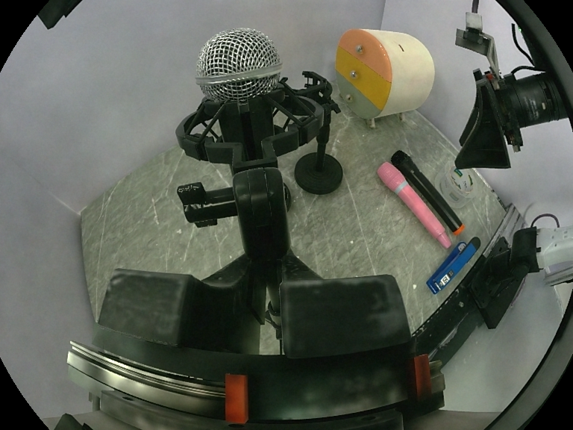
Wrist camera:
Estimate the distance that separates the pink microphone near [414, 204] and the black tripod stand near [262, 235]. I need it in cm.
Answer: 43.5 centimetres
Which is nearer in depth, the black microphone near [455, 224] or the black tripod stand near [262, 235]?
Answer: The black tripod stand
nearer the camera? the spot at [329, 265] or the spot at [183, 171]
Answer: The spot at [329, 265]
From the spot at [90, 201], how far is the black microphone near [455, 224] (cm)?
Answer: 100.3 centimetres
Find the depth of the spot at [90, 201]. I need it in cm.
Answer: 50.2 centimetres
Guess how far the pink microphone near [414, 204] is from the lens. I need it in cm.
Answer: 41.4 centimetres
